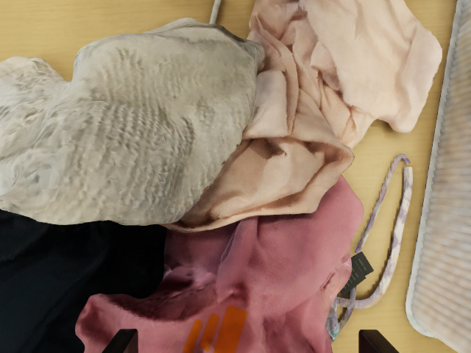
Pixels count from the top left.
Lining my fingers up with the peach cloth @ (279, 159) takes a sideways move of 0.021m to the right.
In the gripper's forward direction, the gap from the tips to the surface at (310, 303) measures 0.069m.
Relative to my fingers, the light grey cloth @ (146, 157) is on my left.
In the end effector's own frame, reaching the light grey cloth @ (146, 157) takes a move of 0.047m to the left, 0.079m up and 0.008m forward.
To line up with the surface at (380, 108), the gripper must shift right.
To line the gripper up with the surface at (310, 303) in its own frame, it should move 0.047m to the right and 0.018m down.
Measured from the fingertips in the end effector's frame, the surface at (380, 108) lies 0.115m to the right, 0.127m up and 0.104m forward.
